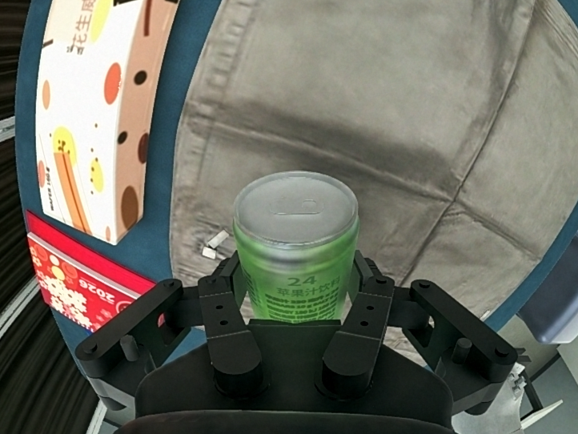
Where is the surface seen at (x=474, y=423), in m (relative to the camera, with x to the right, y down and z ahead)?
(0.312, 0.351, 0.277)

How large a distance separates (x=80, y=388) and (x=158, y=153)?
961 mm

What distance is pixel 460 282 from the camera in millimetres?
240

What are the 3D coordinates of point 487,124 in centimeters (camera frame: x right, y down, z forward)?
(15.6, -7.3, 16.0)

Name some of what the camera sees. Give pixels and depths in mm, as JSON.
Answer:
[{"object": "red desk calendar", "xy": [60, 269], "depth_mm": 244}, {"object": "green drink can", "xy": [282, 267], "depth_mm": 98}]

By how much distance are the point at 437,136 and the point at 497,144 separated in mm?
63

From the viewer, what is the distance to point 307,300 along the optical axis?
0.112m

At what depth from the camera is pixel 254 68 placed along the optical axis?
157 millimetres

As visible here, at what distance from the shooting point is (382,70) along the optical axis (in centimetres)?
15.3

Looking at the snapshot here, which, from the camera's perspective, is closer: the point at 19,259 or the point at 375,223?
the point at 375,223

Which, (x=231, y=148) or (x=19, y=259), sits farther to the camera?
(x=19, y=259)

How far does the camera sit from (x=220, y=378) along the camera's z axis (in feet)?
0.170

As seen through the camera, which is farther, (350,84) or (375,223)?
(375,223)

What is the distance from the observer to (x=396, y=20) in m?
0.135

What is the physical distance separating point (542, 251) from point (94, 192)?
0.458 metres

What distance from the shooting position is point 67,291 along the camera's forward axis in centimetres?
26.3

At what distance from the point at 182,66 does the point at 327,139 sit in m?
0.117

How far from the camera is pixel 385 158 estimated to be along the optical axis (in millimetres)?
181
